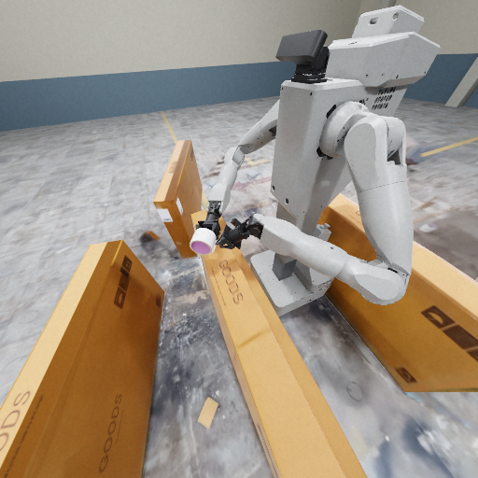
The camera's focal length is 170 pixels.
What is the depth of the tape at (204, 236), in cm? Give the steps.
True size ≈ 9.2 cm
Endpoints: (194, 233), (214, 239)
Size in pixels = √((214 − 194)² + (239 − 233)²) = 21 px
Depth = focal length × true size / size in pixels = 170 × 9.2 / 21 = 74.5 cm
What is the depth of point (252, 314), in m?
0.663
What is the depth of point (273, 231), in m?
0.577
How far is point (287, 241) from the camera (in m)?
0.563
